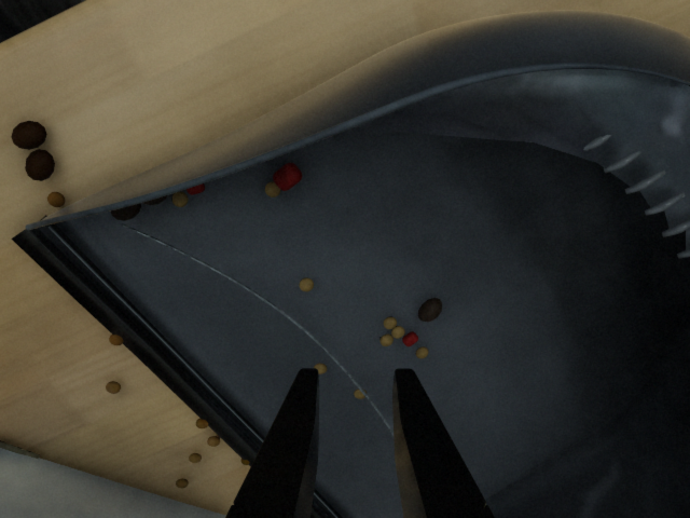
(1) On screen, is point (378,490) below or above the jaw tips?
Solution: below
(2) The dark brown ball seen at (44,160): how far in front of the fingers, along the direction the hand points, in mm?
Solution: around 73 mm
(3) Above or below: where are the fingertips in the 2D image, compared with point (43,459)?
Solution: above
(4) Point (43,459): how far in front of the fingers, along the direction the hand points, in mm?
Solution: around 35 mm
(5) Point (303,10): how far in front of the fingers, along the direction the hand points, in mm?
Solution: around 100 mm
